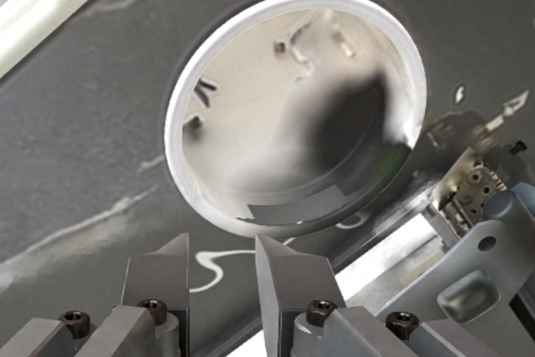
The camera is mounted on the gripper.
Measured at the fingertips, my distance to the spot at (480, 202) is 10.6 cm.
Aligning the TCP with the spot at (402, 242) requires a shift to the right.
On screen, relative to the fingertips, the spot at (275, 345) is lower.
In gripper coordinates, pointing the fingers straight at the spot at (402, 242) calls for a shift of 6.2 cm to the right and 2.1 cm down.
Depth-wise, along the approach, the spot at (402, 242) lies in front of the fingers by 5.8 cm.
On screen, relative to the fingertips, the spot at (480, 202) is higher.
